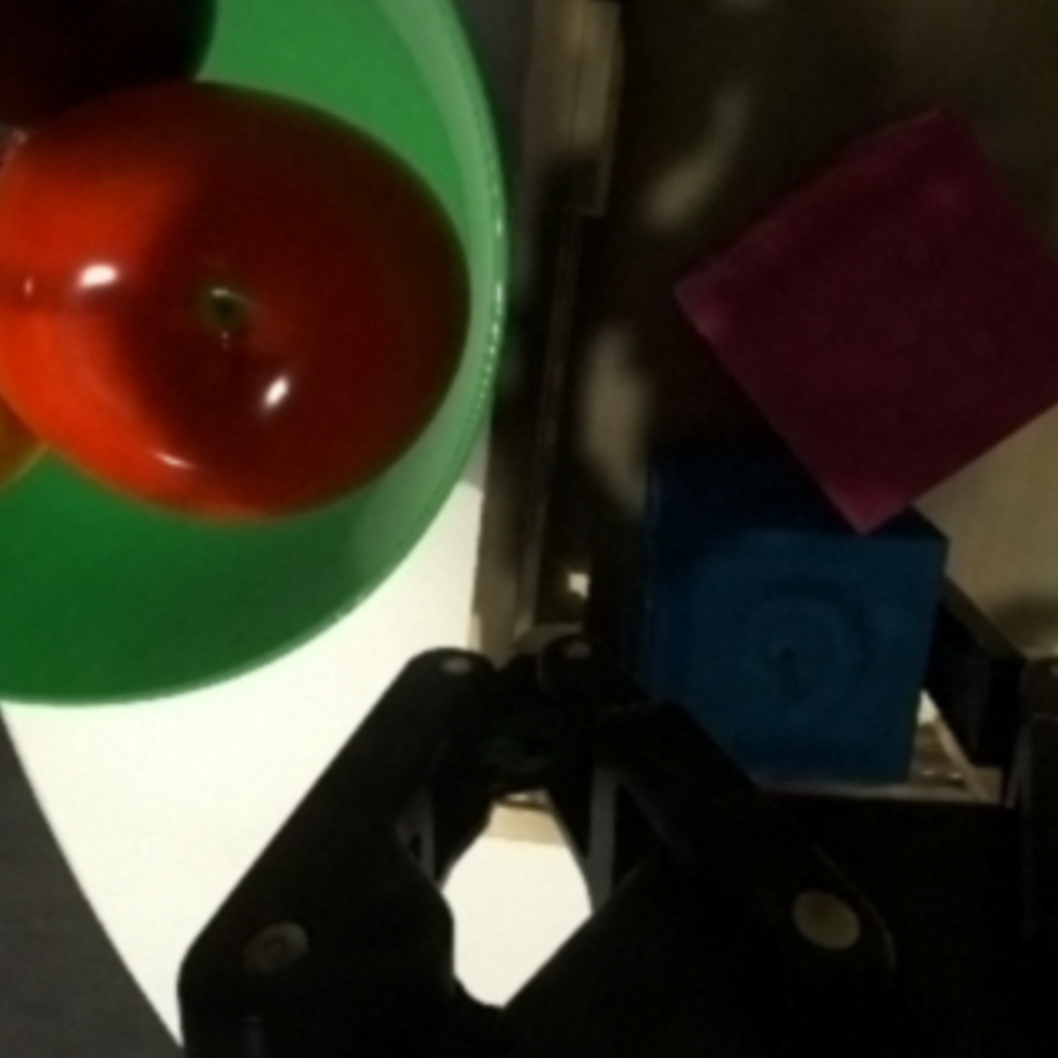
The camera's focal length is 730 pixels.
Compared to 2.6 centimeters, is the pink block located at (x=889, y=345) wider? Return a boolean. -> true
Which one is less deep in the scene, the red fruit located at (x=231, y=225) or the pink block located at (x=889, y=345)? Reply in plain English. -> Comparing the red fruit located at (x=231, y=225) with the pink block located at (x=889, y=345), the nearer to the camera is the red fruit.
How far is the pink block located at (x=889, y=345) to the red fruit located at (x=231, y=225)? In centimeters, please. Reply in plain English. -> Between the pink block located at (x=889, y=345) and the red fruit located at (x=231, y=225), the distance is 10.7 centimeters.
